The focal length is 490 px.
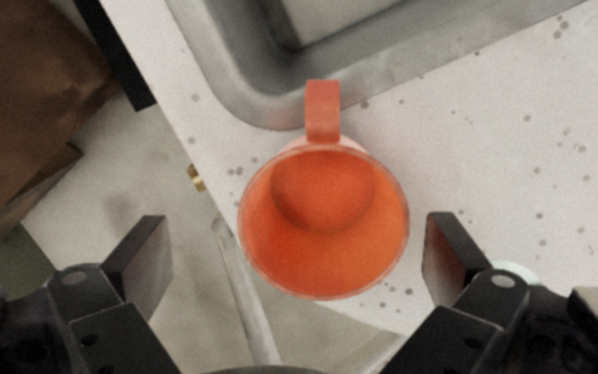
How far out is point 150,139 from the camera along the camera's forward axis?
2.580 feet

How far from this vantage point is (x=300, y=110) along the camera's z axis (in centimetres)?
19.1

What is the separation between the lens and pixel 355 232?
0.20m

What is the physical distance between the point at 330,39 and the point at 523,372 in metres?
0.18

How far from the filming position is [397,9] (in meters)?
0.23

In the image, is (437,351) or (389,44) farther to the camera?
(389,44)

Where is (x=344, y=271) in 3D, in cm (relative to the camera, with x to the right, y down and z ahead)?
(1.7, 3.1, 18.4)

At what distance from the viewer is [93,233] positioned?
852 mm

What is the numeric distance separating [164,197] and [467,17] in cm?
71.1

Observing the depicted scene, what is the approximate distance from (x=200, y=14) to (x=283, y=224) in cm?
8.7

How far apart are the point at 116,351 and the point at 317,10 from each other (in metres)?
0.20

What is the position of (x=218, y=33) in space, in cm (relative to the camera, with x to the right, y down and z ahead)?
(-3.0, -5.7, 18.1)

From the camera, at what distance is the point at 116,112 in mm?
773

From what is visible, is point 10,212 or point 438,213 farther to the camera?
point 10,212

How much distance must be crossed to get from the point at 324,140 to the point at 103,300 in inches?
3.38

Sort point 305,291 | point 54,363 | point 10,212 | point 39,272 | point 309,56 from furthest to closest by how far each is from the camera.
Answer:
point 39,272 > point 10,212 > point 309,56 > point 305,291 > point 54,363

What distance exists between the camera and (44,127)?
653mm

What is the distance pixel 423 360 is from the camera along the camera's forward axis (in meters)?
0.08

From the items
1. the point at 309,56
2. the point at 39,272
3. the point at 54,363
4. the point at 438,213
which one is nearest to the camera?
the point at 54,363

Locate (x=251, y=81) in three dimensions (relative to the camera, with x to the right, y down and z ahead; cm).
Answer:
(-1.8, -4.1, 18.8)

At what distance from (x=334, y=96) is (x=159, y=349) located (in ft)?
0.33

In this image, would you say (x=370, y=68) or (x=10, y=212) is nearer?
(x=370, y=68)

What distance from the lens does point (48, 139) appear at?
0.65m
